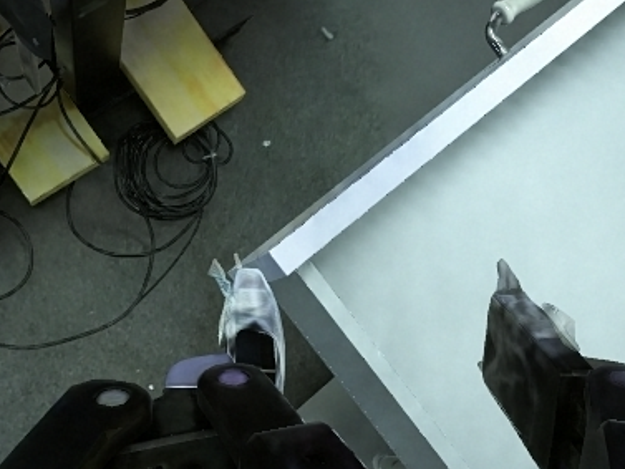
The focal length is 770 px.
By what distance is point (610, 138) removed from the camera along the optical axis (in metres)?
0.63

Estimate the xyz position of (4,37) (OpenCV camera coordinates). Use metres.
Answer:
(-0.448, -0.287, 1.108)

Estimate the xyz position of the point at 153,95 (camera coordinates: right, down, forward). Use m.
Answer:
(-0.246, -0.215, 1.182)

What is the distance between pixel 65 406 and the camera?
11.1 cm

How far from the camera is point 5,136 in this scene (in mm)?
1110

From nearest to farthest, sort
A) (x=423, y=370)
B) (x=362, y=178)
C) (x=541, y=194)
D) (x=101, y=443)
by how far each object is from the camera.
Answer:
(x=101, y=443) → (x=362, y=178) → (x=423, y=370) → (x=541, y=194)

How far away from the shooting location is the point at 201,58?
47.74 inches

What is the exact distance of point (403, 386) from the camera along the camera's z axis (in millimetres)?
461

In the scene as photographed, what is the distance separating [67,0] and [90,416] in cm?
81.9

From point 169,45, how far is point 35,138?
9.97 inches

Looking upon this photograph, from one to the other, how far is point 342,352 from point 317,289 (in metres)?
0.06

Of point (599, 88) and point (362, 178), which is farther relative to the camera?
point (599, 88)

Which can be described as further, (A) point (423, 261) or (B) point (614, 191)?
(B) point (614, 191)

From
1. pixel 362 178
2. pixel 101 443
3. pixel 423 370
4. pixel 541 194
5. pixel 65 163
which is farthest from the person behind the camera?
pixel 65 163

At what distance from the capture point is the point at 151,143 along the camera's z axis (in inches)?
50.66

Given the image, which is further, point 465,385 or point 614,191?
point 614,191

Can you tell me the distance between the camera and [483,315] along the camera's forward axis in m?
0.57

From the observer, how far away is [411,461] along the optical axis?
0.52 meters

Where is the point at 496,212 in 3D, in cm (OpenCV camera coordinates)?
(13.9, -1.6, 58.8)

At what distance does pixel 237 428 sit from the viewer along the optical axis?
0.11 metres

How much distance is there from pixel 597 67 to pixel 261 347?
0.57m

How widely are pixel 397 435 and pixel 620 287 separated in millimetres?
230

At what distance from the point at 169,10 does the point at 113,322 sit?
1.656 ft
